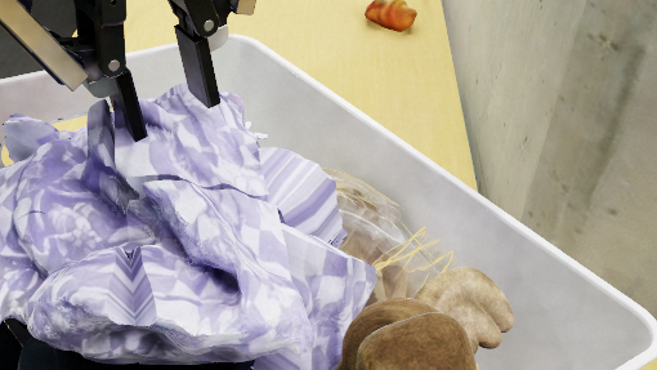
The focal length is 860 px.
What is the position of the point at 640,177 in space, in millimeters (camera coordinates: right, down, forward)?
(210, -5, 600)

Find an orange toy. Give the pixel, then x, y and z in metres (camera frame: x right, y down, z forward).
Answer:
(401,12), at (0.091, -0.216, 1.090)

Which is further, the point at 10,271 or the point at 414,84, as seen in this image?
the point at 414,84

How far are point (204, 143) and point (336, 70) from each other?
0.590m

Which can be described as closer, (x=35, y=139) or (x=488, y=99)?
(x=35, y=139)

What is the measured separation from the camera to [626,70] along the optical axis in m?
0.558

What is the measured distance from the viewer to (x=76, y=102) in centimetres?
58.7

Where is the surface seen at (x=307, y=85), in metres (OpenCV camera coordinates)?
(-0.015, -0.069, 0.597)

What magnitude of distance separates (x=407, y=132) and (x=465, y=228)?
1.276 ft

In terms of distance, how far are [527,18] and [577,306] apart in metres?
0.316

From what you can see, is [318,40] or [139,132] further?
[318,40]

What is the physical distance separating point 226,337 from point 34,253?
104 millimetres

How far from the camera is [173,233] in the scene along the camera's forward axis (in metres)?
0.390

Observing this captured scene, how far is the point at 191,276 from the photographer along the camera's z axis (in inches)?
14.77

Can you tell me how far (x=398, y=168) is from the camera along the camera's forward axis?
0.542 m

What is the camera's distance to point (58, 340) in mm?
368

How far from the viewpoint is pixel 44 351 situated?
0.414 meters

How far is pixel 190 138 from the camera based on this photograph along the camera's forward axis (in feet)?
1.351
